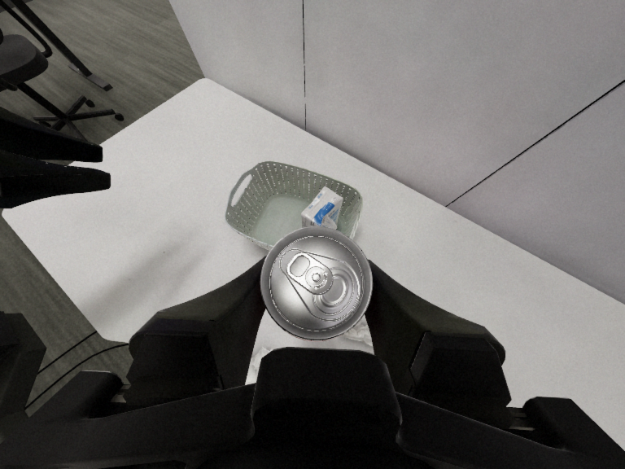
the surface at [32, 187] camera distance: 17.0 cm
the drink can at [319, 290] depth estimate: 8.6 cm
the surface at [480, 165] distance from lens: 30.1 cm
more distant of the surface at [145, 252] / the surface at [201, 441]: the surface at [145, 252]
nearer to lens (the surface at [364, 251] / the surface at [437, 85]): the surface at [437, 85]
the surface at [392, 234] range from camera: 37.8 cm
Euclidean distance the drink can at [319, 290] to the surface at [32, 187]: 28.8 cm
